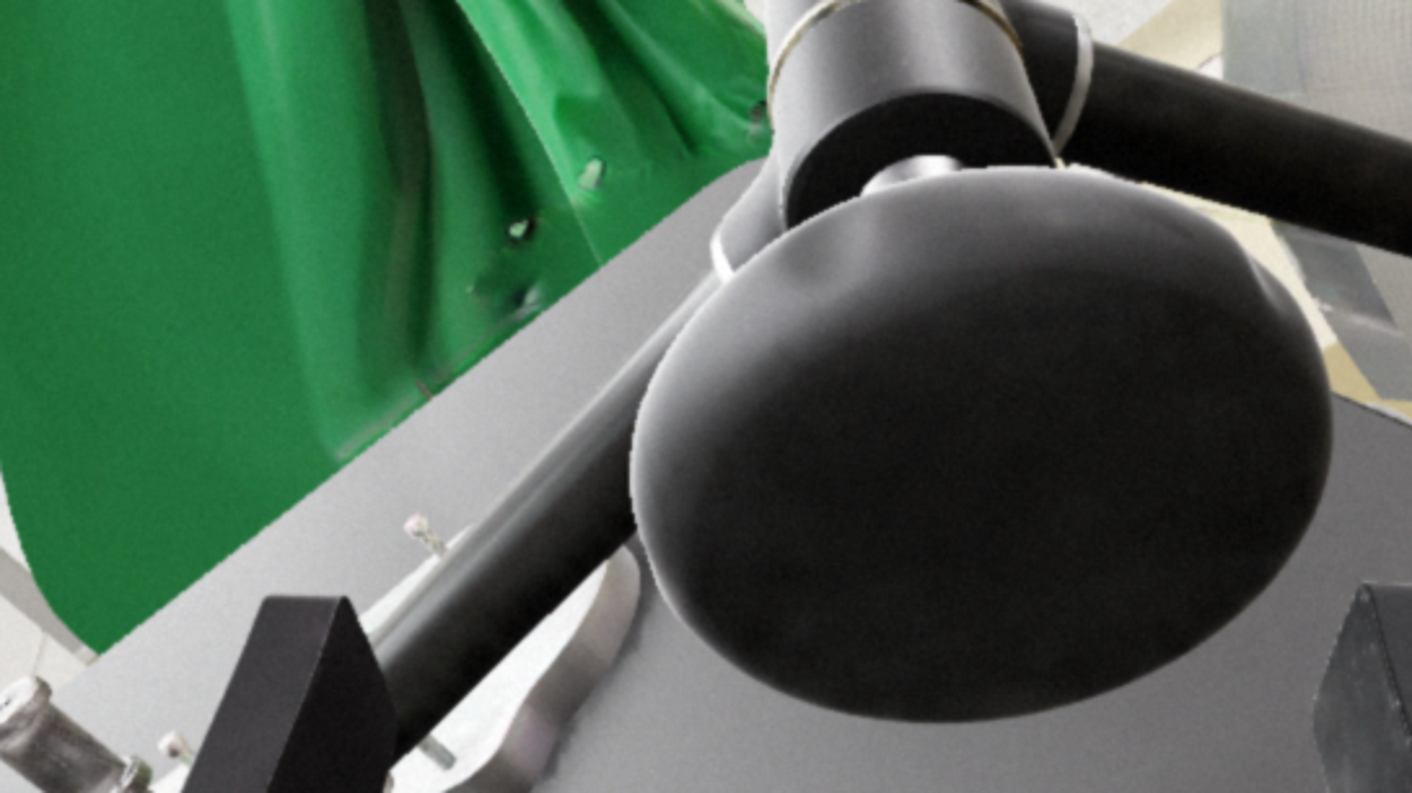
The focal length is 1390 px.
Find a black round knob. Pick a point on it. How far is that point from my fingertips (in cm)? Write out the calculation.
Where the fingertips would meet: pixel (863, 533), depth ≈ 13.5 cm
Black round knob: pixel (978, 335), depth ≈ 12.0 cm
Ahead = object depth - fingertip depth = 12.0 - 13.5 = -1.5 cm
Right of the fingertips ≈ 1.0 cm
Down from the fingertips ≈ -2.0 cm
Straight-line distance = √(ahead² + right² + down²) = √((-1.5)² + 1.0² + (-2.0)²) = 2.7 cm
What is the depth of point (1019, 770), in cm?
39.6
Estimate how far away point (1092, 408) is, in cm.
12.6
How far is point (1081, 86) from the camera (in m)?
0.210
